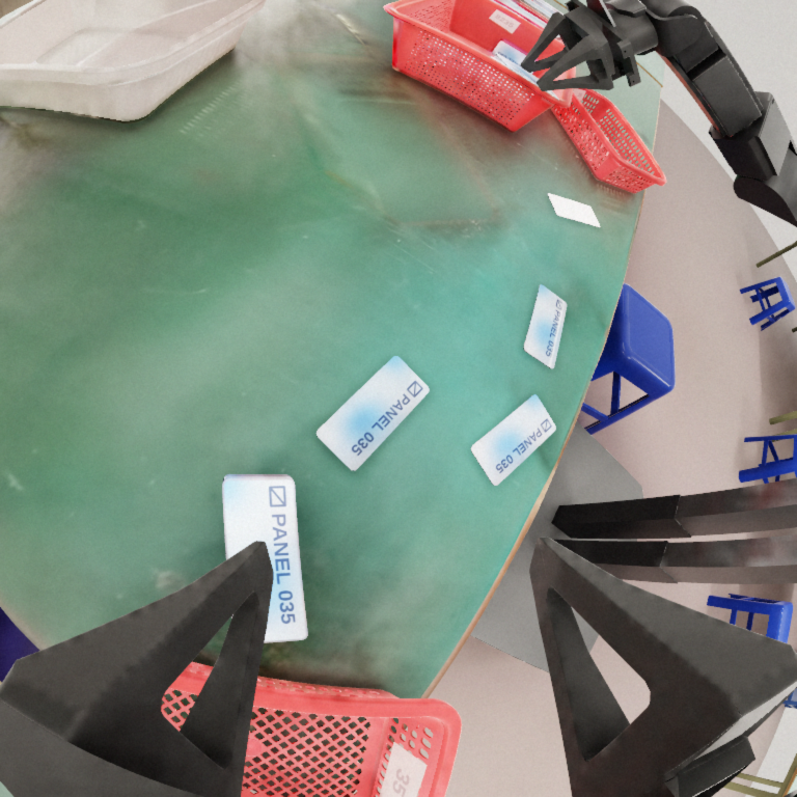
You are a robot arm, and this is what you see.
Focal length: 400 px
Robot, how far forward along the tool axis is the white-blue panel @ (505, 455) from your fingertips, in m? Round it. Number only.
0.18
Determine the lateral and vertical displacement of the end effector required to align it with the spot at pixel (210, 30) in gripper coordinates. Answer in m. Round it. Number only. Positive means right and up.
-0.17, 0.32
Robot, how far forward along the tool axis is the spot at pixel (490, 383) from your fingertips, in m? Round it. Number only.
0.21
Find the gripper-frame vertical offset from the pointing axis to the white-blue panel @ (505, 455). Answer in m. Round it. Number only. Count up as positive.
-0.07
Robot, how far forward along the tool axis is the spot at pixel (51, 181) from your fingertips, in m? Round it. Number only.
0.20
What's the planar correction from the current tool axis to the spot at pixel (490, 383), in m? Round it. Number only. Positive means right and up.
0.07, -0.02
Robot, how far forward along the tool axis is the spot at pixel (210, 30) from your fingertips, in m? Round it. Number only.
0.25
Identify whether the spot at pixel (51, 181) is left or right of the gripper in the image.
left
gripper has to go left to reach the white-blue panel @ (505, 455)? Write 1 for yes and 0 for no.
0
